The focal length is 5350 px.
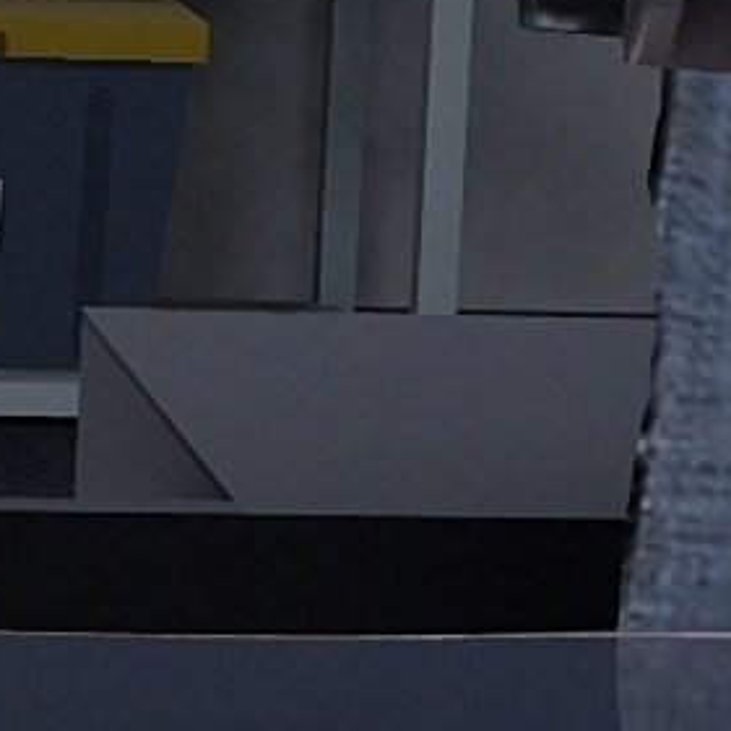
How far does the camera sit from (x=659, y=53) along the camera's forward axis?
1.492 ft

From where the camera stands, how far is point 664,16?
451 mm

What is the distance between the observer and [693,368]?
26.62 inches

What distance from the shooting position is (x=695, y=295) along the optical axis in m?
0.674
